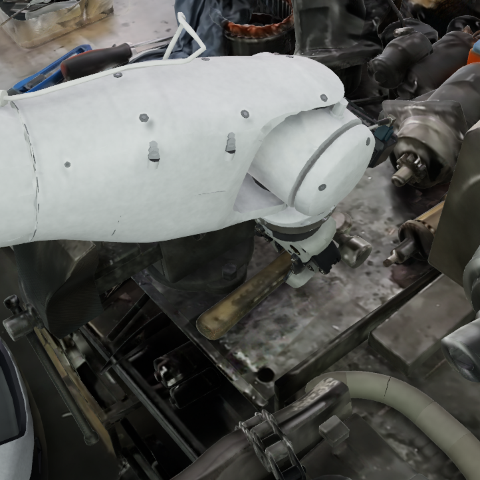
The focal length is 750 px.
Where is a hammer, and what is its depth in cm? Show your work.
Location: (246, 300)
Edge pixels: (239, 285), (255, 306)
Size in the image = sqrt((255 - 239)^2 + (306 - 285)^2) = 26 px
Physical size: about 2.7 cm
Depth = focal length * physical size / size in the image = 750 * 2.7 / 26 = 77.9 cm
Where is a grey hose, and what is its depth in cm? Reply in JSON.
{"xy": [463, 449], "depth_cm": 59.8}
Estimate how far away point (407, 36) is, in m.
0.876
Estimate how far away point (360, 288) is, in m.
0.744
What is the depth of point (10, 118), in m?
0.390
